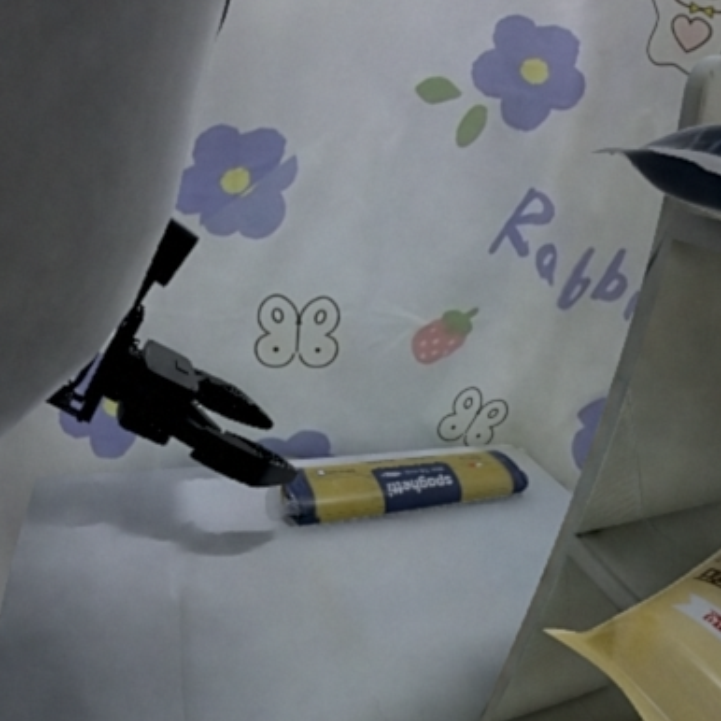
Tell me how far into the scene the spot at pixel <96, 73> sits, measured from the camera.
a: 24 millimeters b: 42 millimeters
b
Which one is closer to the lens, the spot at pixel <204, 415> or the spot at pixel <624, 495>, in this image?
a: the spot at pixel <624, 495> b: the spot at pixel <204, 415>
a
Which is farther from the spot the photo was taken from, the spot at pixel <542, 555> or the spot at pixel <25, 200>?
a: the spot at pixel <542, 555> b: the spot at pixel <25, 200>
a
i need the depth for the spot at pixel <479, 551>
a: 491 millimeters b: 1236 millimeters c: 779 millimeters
a
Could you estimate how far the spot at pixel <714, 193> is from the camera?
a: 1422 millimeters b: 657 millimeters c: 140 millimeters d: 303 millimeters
c
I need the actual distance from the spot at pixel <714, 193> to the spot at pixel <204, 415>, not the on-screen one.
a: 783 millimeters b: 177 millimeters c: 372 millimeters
c
